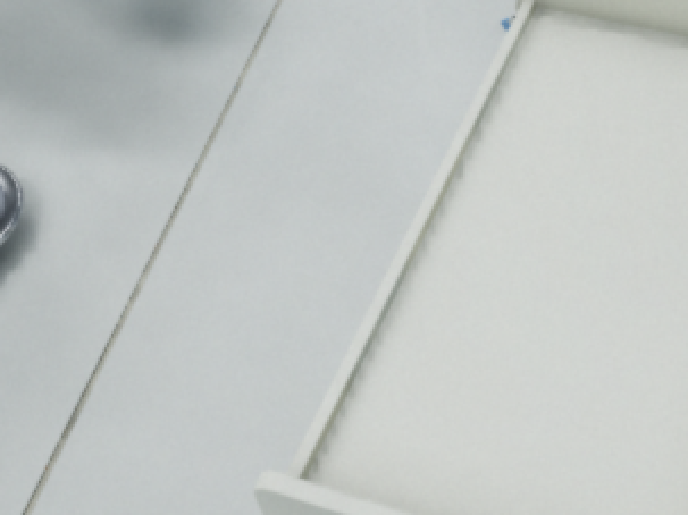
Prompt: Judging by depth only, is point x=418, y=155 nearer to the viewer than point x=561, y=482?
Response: No

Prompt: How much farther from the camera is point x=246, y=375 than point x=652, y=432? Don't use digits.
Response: Two hundred thirty-four millimetres

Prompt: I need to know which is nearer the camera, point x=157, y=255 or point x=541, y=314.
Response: Point x=541, y=314

